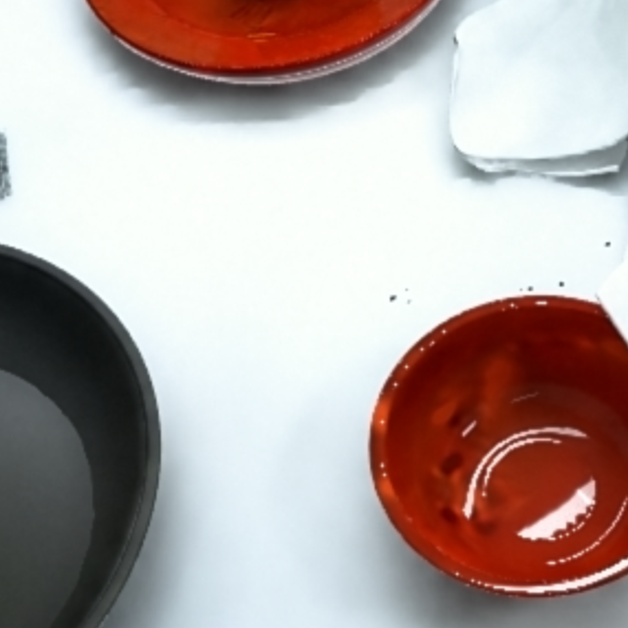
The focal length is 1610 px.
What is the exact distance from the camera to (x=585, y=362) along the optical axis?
828 millimetres

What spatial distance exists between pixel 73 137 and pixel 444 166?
233 mm

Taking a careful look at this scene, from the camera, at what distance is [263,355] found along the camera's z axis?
89.9 centimetres

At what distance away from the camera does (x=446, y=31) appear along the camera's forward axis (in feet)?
3.328

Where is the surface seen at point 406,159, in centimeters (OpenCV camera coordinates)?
(5.5, -9.2, 96.2)

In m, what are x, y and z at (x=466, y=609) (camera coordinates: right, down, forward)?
(0.075, 0.147, 0.795)

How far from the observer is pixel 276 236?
944 mm

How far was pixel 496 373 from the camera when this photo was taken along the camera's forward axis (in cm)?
83.9

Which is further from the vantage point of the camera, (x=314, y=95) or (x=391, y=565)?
(x=314, y=95)

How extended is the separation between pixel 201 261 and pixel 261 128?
10.2 centimetres

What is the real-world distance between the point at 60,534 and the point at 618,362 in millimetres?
303

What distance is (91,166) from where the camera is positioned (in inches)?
39.22

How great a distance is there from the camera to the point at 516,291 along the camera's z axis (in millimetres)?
896

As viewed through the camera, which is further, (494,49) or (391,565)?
(494,49)

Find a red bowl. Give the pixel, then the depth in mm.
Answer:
[554, 413], 841 mm

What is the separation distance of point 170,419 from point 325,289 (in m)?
0.115

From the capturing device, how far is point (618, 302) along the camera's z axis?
0.776 metres
